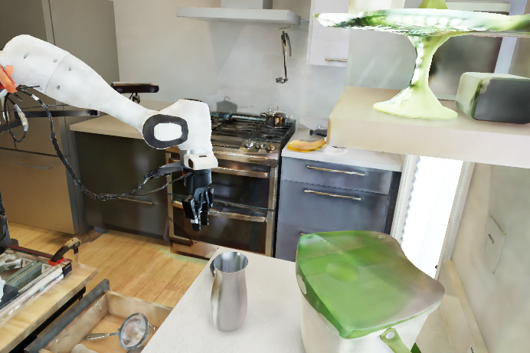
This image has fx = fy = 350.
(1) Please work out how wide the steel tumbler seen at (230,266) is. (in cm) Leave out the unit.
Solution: 7.8
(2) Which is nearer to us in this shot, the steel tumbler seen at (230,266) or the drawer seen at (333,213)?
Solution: steel tumbler
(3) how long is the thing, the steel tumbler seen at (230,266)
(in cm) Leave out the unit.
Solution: 17.0
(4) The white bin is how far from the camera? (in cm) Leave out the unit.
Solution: 59.7
